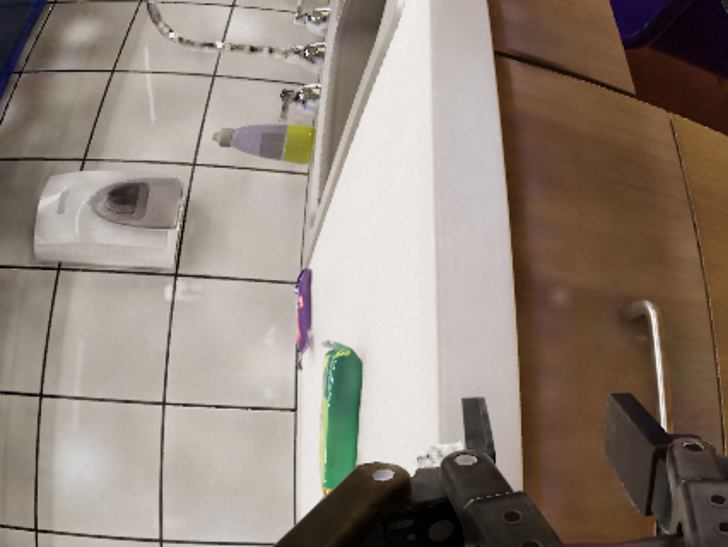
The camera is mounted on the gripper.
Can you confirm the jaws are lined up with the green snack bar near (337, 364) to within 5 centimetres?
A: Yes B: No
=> B
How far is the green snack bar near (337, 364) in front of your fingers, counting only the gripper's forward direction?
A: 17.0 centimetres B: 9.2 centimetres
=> A
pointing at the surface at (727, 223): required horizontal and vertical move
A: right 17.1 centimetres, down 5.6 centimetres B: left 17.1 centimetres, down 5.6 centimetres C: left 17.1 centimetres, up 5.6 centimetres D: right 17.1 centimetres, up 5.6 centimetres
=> D
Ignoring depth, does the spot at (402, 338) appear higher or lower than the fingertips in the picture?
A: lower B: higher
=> B
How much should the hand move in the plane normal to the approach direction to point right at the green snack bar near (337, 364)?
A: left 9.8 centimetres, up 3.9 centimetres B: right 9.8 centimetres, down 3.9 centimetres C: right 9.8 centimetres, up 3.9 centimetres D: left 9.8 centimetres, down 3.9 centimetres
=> D
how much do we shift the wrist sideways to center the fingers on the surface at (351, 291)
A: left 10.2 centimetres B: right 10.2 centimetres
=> A
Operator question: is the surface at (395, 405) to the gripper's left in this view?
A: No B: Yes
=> B
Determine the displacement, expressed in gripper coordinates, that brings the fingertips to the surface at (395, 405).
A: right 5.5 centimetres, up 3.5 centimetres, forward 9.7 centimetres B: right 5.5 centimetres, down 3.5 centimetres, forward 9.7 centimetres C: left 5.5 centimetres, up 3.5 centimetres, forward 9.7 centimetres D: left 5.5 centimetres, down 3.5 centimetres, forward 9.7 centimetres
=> D
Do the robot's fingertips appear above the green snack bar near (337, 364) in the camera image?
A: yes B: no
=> B
